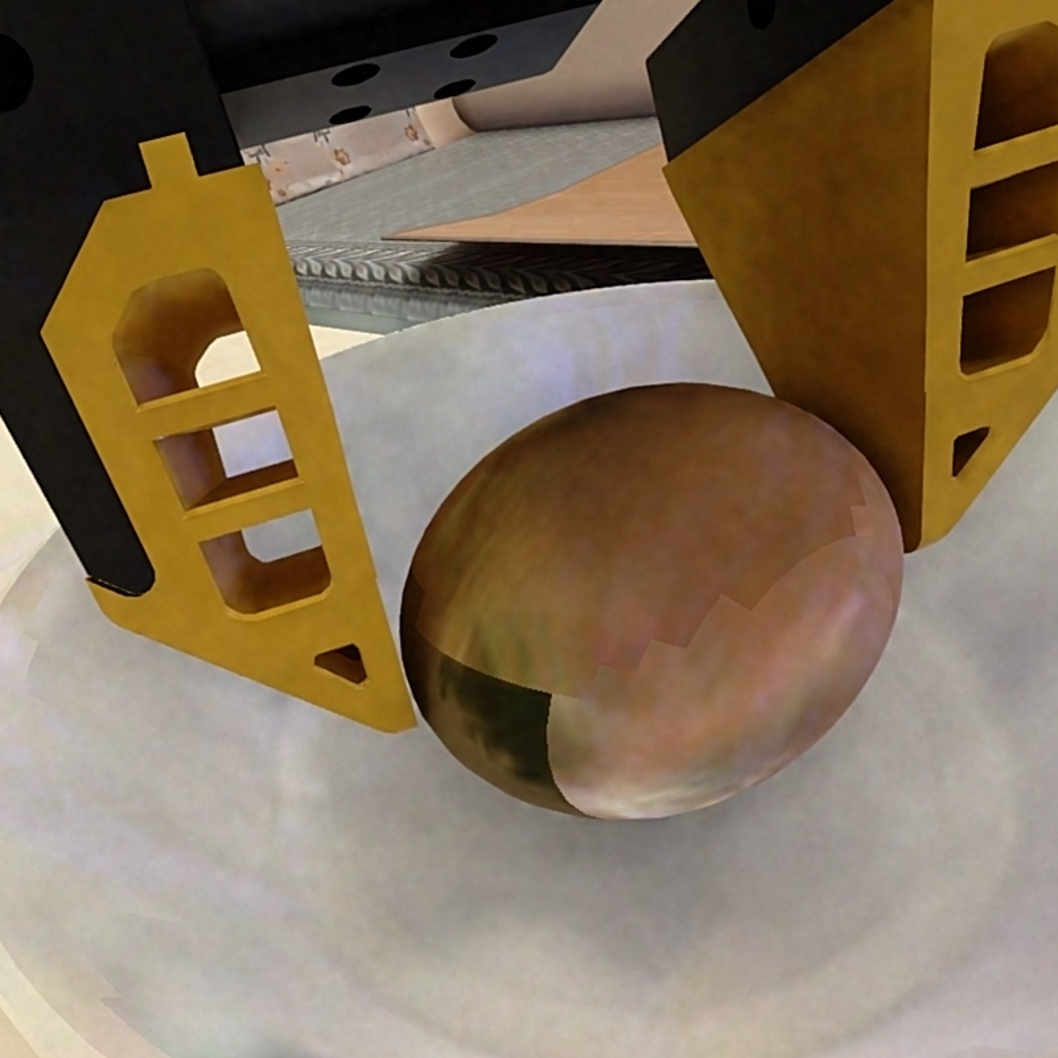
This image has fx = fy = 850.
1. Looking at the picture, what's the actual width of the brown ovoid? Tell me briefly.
Somewhere near 5.4 centimetres.
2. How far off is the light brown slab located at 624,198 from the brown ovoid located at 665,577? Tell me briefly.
I'd say 71.6 centimetres.
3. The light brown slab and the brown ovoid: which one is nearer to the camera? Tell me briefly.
The brown ovoid is in front.
